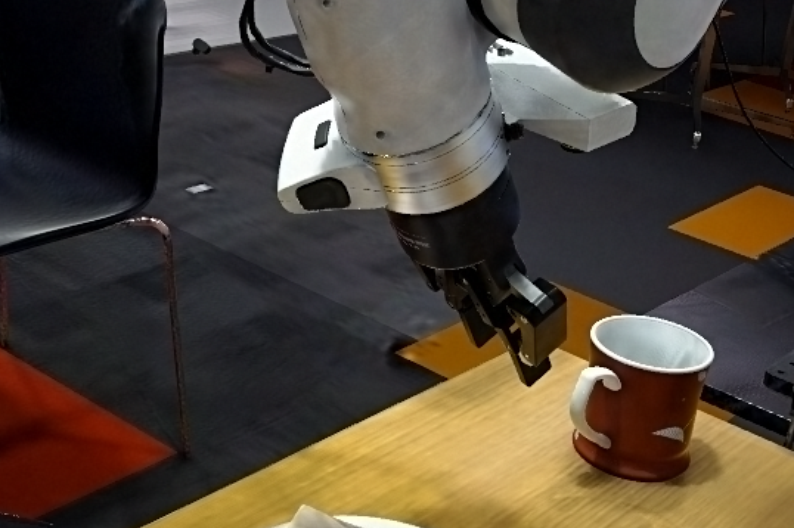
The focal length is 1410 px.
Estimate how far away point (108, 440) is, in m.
2.44
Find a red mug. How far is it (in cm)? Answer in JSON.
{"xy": [647, 372], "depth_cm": 100.9}
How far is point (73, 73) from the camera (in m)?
2.35
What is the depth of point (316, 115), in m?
0.81
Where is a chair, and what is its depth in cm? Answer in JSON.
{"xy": [106, 70], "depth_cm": 229.6}
